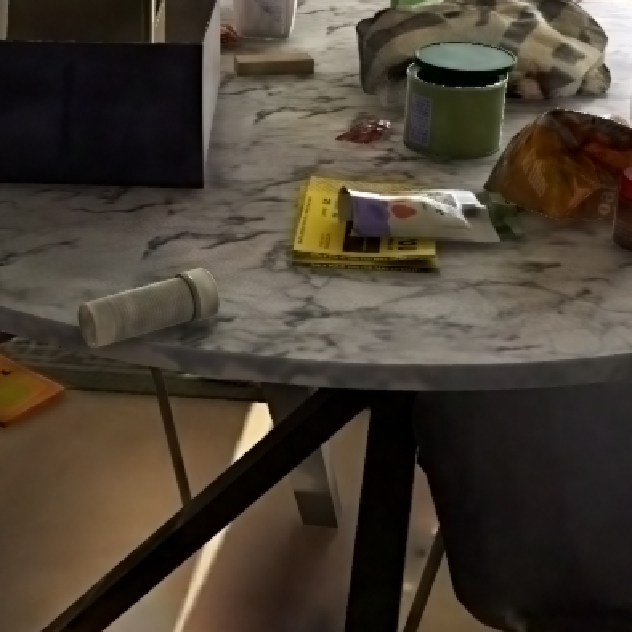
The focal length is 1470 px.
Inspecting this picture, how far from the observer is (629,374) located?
94.0 cm

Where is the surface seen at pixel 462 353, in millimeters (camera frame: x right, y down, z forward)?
(92, 24, 926)

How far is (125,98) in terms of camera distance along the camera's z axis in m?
1.120

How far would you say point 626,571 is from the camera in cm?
120.6

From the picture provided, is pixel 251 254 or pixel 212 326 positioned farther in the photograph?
pixel 251 254

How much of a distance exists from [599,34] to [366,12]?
0.304m

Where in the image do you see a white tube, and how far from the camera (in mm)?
[159, 302], 919 mm

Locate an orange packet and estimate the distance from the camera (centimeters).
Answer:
[536,177], 111.3 centimeters

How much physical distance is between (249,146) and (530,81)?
0.957ft

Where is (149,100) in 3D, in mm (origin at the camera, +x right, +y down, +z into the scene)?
(-128, -166, 1121)

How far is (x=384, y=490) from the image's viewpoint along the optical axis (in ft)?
4.790

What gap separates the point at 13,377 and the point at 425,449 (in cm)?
112.6

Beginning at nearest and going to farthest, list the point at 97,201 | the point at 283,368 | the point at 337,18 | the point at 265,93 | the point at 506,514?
1. the point at 283,368
2. the point at 97,201
3. the point at 506,514
4. the point at 265,93
5. the point at 337,18

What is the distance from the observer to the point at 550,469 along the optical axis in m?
1.348

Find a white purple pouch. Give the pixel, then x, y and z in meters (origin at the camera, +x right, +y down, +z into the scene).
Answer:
[377,207], at (0.045, -0.079, 1.067)

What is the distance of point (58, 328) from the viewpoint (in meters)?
0.943

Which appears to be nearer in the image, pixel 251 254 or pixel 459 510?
pixel 251 254

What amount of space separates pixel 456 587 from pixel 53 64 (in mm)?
528

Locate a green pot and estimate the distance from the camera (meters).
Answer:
(475, 113), 1.216 meters

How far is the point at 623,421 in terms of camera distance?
1434mm

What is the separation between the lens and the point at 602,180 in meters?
1.106
